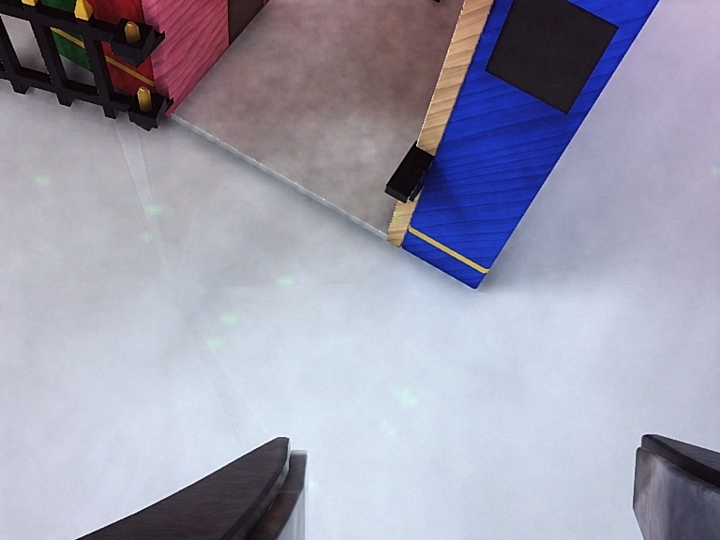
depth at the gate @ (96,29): 245 mm.
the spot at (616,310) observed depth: 286 mm.
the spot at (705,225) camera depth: 306 mm.
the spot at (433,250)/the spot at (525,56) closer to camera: The spot at (525,56).
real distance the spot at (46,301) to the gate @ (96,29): 86 mm.
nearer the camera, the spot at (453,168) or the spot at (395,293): The spot at (453,168).
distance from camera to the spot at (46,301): 263 mm.
